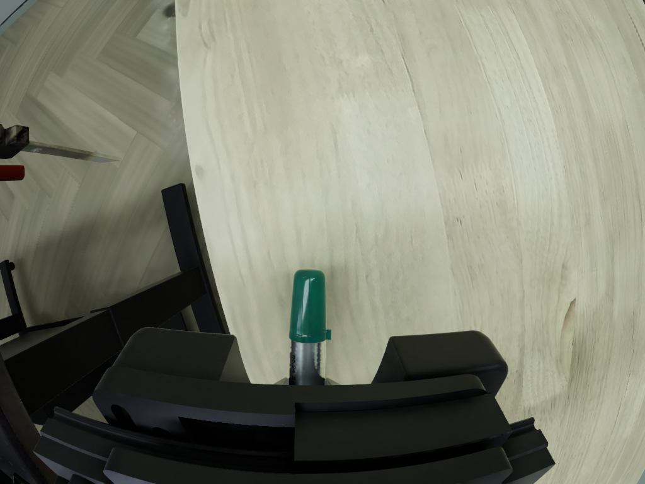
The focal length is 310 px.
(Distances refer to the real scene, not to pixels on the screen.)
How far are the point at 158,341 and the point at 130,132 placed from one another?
1.086 metres

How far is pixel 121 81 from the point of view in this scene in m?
0.829

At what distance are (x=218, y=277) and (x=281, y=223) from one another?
49mm

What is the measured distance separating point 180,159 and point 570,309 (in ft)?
3.184

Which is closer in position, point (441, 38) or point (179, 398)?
point (179, 398)

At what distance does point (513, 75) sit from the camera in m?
0.155

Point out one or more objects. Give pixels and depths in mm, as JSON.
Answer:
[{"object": "marker", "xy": [312, 358], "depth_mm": 134}]

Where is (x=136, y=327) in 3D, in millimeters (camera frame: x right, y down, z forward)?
(-337, 155, 470)

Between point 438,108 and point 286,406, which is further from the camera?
point 438,108

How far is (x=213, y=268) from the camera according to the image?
0.172 metres

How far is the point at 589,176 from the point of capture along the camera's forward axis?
0.524ft

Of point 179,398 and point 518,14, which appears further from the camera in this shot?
point 518,14

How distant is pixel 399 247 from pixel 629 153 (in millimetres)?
227

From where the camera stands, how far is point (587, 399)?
17.7 cm

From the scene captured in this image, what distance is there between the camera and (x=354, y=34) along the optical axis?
156 mm

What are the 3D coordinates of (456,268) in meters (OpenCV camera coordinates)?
(0.079, 0.015, 0.168)

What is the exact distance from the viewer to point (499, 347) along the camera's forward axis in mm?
173

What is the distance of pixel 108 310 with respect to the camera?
0.412 meters
